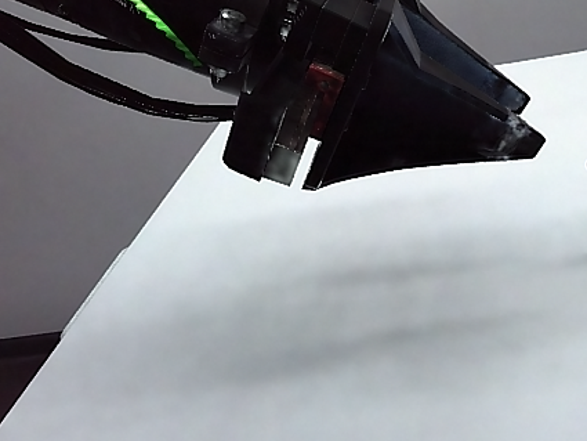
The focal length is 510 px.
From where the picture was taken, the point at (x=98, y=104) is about 100.6 centimeters away.
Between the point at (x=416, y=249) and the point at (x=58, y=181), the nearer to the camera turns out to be the point at (x=416, y=249).
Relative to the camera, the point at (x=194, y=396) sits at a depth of 26.7 centimeters.
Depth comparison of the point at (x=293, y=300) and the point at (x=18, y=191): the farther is the point at (x=18, y=191).
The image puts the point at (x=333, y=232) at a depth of 32.6 centimeters.
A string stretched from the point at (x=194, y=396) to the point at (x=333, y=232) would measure 11.3 centimeters.
